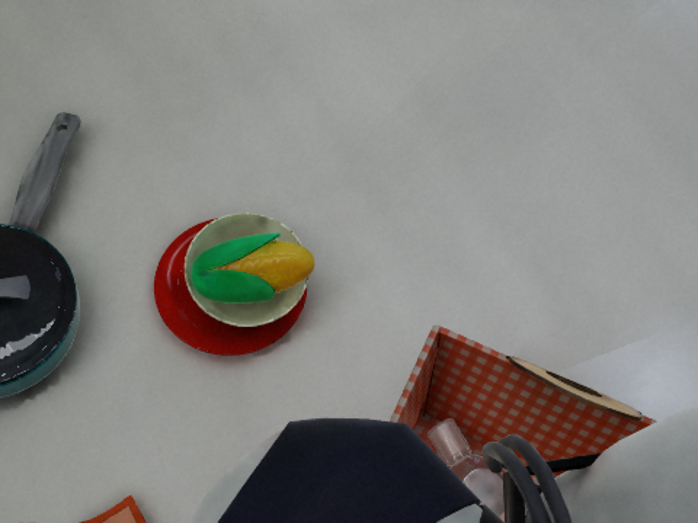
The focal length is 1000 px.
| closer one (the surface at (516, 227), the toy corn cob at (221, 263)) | The toy corn cob at (221, 263). |
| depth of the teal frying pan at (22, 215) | 675 mm. |
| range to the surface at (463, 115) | 770 mm. |
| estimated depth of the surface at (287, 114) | 756 mm. |
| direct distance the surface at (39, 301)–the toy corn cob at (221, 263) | 116 mm. |
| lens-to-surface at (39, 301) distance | 637 mm. |
